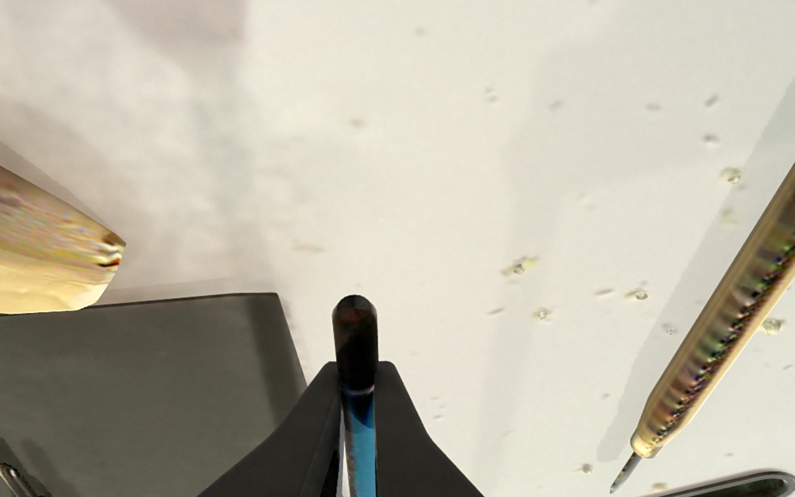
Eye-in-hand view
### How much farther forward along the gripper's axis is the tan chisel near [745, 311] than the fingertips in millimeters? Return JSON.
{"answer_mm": 28}

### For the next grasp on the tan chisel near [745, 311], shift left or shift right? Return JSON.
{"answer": "right"}

